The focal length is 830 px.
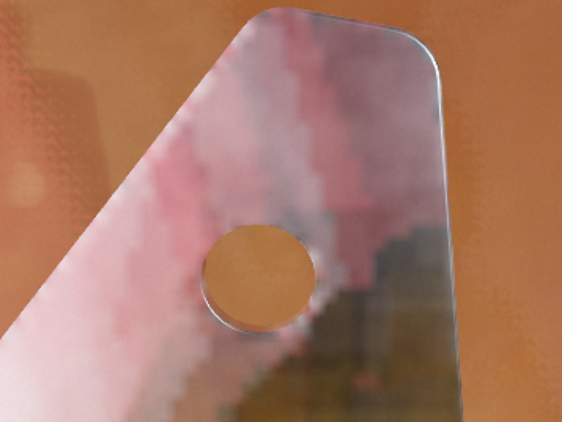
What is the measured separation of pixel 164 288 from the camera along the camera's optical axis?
2.74 inches

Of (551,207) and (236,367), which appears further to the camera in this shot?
(551,207)

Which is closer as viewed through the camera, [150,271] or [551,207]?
[150,271]

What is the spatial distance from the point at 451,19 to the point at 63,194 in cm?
8.3

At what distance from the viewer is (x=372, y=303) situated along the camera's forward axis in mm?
69

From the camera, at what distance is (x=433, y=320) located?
0.225ft

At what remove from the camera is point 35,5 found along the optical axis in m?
0.160

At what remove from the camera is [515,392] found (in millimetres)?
172

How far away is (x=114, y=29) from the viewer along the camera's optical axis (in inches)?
6.31

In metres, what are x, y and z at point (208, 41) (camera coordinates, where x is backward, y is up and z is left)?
(-0.159, 0.032, 0.014)

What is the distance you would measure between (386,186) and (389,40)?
1.2cm

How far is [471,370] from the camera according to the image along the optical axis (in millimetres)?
172

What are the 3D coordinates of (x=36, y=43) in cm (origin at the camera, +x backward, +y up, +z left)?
(-16.2, 3.2, 4.6)

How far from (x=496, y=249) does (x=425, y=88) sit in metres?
0.108

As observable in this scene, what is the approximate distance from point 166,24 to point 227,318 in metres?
0.100

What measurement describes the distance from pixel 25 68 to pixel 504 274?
102 mm

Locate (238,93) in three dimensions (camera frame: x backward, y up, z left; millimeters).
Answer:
(-65, 9, 3)

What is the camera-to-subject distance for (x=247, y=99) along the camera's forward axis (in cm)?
6.5

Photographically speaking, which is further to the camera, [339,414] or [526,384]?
[526,384]

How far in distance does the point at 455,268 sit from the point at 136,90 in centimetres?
7.2

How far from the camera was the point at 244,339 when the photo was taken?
0.070 meters
